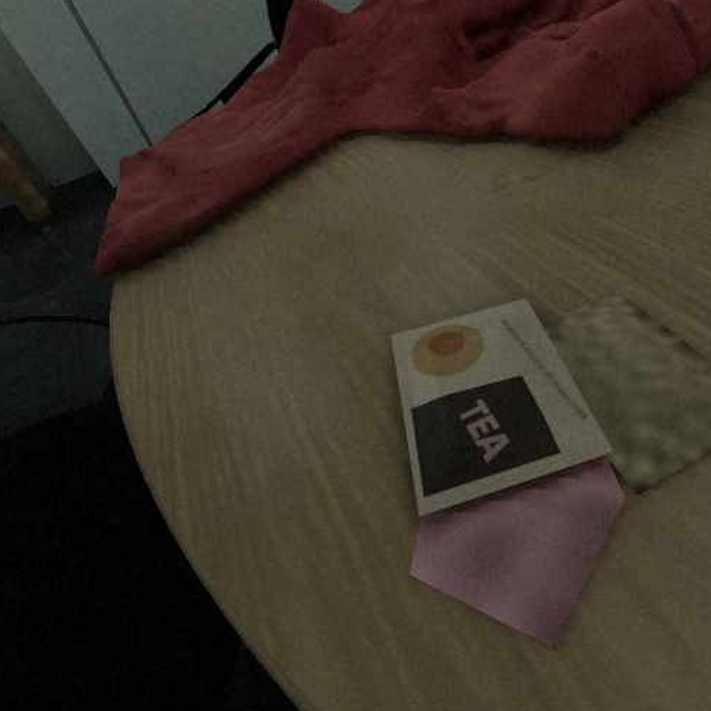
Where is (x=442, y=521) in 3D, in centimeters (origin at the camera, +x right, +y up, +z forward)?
(2.3, -4.1, 12.2)

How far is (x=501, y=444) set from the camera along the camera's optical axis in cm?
12.3

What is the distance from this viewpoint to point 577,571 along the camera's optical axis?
104mm

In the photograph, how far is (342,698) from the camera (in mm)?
107

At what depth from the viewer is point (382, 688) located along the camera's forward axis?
10.5 cm

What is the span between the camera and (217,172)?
11.56 inches

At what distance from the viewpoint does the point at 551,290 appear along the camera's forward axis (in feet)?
0.54

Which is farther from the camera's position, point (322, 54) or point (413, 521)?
point (322, 54)

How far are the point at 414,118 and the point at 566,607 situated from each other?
29.0cm

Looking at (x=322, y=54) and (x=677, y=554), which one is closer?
(x=677, y=554)

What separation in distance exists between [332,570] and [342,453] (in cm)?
3.3

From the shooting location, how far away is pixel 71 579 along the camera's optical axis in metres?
0.48

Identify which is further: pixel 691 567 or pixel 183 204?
pixel 183 204

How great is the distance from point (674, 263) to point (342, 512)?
141mm

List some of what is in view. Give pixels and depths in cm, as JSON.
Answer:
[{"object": "coral red cloth", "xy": [527, 64], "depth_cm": 25.6}]

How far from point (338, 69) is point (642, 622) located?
1.207 feet

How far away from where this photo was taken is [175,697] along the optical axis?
394mm

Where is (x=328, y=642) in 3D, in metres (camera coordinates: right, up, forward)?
(-0.005, -0.063, 0.115)
